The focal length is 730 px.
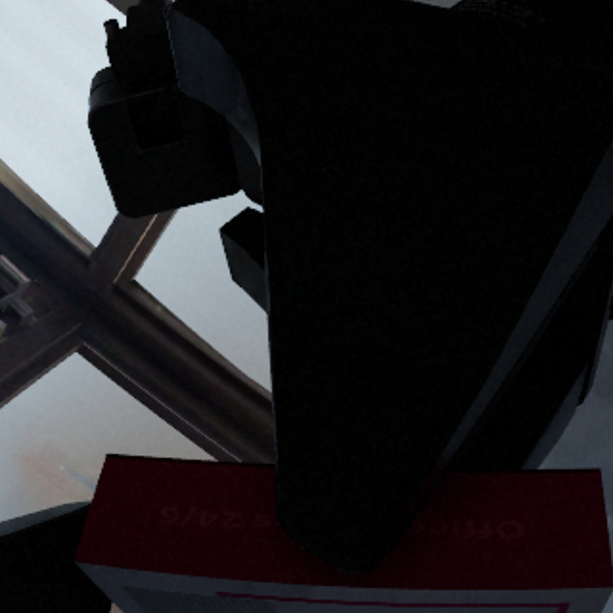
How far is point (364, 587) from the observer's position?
0.259 ft

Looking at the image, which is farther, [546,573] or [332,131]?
[332,131]

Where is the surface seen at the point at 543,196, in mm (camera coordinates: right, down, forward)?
(32, -15, 95)

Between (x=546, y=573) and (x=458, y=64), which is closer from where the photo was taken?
(x=546, y=573)

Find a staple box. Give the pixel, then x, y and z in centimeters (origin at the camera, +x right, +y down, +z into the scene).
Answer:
(181, 579), at (-1.6, 3.3, 8.5)

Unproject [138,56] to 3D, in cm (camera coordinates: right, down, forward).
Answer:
(-4.8, -6.7, 18.8)

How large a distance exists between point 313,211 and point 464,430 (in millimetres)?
40

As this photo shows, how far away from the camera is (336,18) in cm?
12.7

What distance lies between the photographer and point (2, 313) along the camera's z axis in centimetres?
96.6

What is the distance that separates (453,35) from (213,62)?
0.050m

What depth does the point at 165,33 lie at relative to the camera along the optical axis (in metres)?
0.185

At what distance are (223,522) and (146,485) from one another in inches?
0.49

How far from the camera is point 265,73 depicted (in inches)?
4.89

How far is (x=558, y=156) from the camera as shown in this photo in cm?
9.7

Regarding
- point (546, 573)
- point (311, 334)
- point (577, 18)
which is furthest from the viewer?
point (577, 18)

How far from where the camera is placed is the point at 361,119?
4.40 inches

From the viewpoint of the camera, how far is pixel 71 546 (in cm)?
9.7
